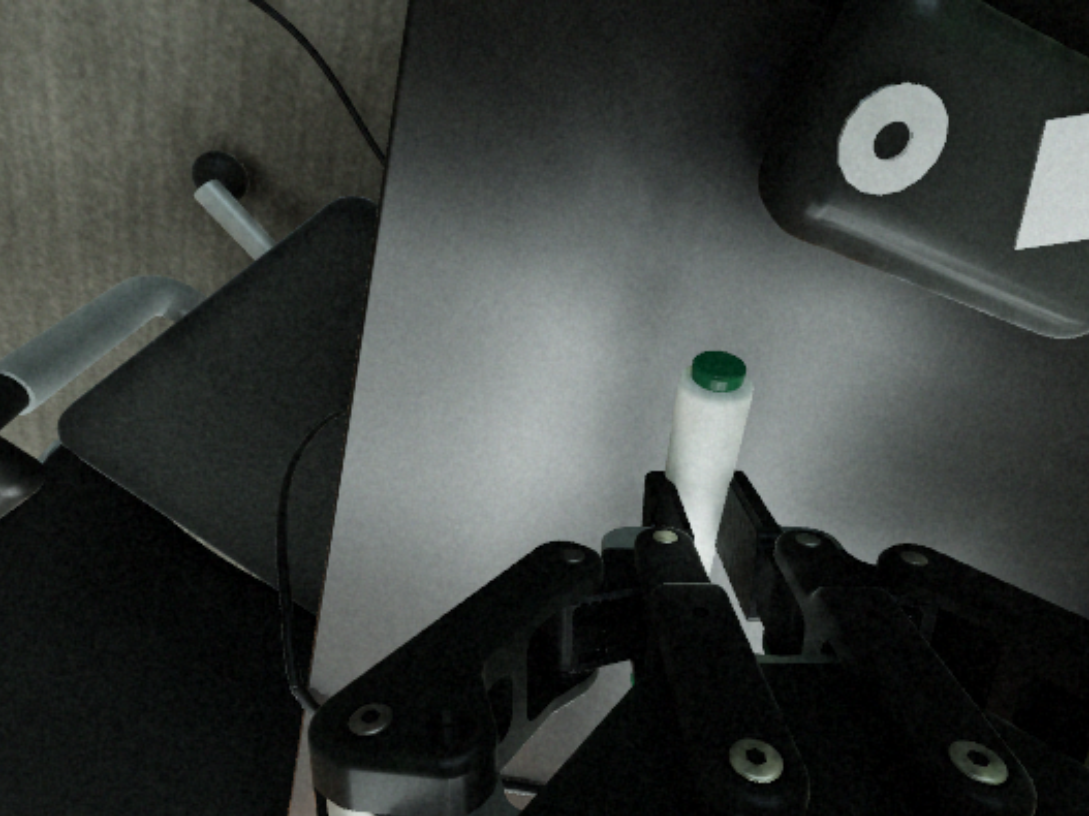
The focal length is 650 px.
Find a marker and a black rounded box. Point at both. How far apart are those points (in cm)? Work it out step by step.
Marker: at (711, 438), depth ~ 14.7 cm
Black rounded box: at (1056, 168), depth ~ 13.8 cm
Offset across the image ~ 9.2 cm
Depth offset = 14.7 - 13.8 = 0.9 cm
Distance = sqrt(offset across the image**2 + depth offset**2) = sqrt(9.2**2 + 0.9**2) = 9.2 cm
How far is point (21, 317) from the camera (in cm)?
101.3
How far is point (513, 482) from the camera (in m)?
0.236
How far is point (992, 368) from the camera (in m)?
0.210
